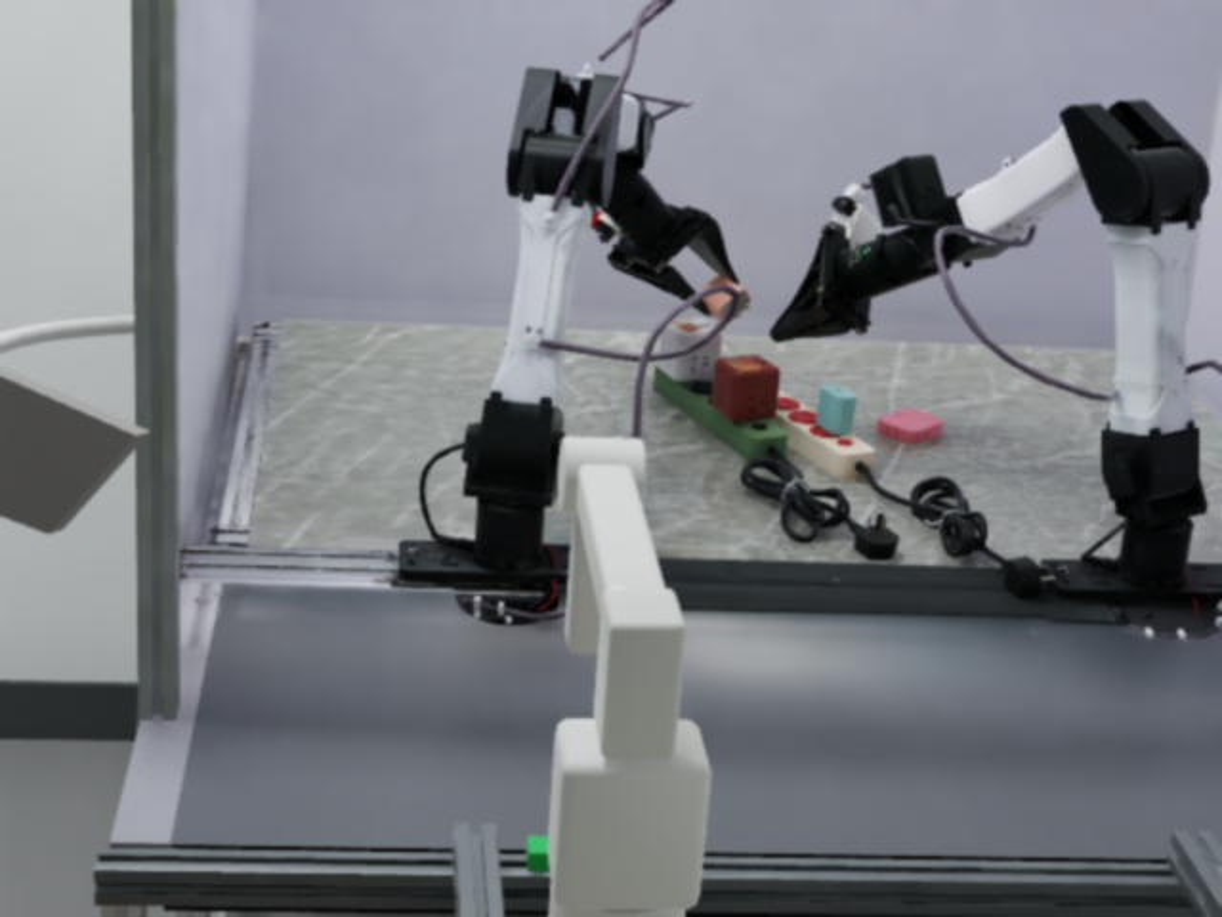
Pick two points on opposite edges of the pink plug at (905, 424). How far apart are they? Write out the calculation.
Actual size ~ 7.2 cm
Opposite edges: (878, 418), (941, 434)
Apparent size = sqrt((941 - 878)**2 + (434 - 418)**2) = 65 px
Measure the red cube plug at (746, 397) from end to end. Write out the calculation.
Actual size ~ 7.5 cm
Opposite edges: (746, 355), (746, 422)
Apparent size = 422 - 355 = 67 px
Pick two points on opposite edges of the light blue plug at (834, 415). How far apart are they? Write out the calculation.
Actual size ~ 5.3 cm
Opposite edges: (831, 433), (840, 386)
Apparent size = sqrt((840 - 831)**2 + (433 - 386)**2) = 48 px
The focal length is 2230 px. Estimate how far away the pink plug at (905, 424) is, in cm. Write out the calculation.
Distance from the camera = focal length * actual size / apparent size = 2230 * 7.2 / 65 = 247.0 cm
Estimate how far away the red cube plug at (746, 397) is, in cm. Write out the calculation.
Distance from the camera = focal length * actual size / apparent size = 2230 * 7.5 / 67 = 249.6 cm
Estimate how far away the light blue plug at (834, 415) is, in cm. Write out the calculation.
Distance from the camera = focal length * actual size / apparent size = 2230 * 5.3 / 48 = 246.2 cm
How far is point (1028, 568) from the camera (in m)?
2.072
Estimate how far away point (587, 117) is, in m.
2.053
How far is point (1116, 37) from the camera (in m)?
2.720
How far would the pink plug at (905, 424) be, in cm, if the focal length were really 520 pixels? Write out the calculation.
Distance from the camera = focal length * actual size / apparent size = 520 * 7.2 / 65 = 57.6 cm
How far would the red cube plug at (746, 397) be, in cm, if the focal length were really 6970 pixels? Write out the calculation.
Distance from the camera = focal length * actual size / apparent size = 6970 * 7.5 / 67 = 780.2 cm
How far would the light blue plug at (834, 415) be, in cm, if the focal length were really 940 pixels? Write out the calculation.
Distance from the camera = focal length * actual size / apparent size = 940 * 5.3 / 48 = 103.8 cm
